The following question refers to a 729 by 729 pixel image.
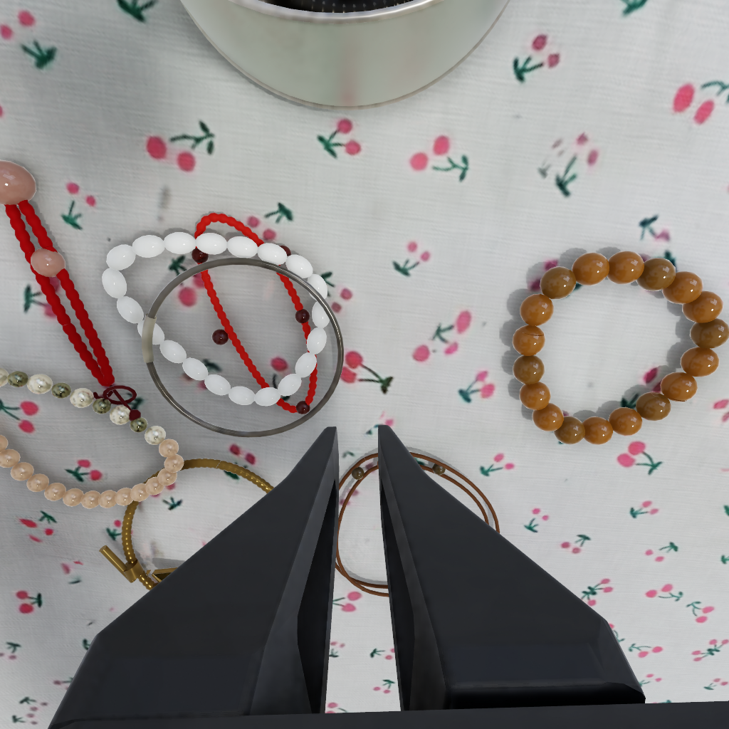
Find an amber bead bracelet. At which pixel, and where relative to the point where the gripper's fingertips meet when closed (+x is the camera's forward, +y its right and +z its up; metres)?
(683, 385), offset (0.025, 0.113, 0.015)

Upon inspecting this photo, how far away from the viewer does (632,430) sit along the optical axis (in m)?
0.149

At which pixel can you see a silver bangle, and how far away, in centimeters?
(148, 329), 13.2 centimeters

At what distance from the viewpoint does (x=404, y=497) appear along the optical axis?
0.072m

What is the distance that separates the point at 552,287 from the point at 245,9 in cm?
10.8

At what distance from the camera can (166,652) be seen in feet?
0.136

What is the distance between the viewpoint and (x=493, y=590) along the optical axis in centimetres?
4.9

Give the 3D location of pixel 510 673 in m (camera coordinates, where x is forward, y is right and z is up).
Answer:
(0.039, 0.014, -0.030)

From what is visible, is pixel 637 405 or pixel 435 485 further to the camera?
pixel 637 405

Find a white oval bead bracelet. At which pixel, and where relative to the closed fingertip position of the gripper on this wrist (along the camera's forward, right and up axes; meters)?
(187, 241), offset (0.007, -0.052, 0.060)

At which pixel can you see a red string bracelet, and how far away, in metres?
[225, 334], 0.143 metres

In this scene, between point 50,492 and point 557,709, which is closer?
point 557,709

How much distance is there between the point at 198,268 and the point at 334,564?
0.094 m

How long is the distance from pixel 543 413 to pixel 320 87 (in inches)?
4.87

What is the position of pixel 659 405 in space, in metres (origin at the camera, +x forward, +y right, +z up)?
(0.146, 0.105, -0.015)

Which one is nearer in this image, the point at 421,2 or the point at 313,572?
the point at 421,2

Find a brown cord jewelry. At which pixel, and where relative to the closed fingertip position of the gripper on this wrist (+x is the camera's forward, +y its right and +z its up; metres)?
[355,473], offset (0.042, -0.002, -0.020)

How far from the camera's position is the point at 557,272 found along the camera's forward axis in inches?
5.17

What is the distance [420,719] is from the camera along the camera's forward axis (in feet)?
0.120

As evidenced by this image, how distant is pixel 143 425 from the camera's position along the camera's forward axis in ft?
0.470

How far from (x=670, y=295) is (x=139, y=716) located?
164 mm

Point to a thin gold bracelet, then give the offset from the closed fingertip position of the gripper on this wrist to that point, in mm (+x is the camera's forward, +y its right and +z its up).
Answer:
[135, 572], offset (45, -89, -60)

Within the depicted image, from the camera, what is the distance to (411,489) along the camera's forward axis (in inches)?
2.95
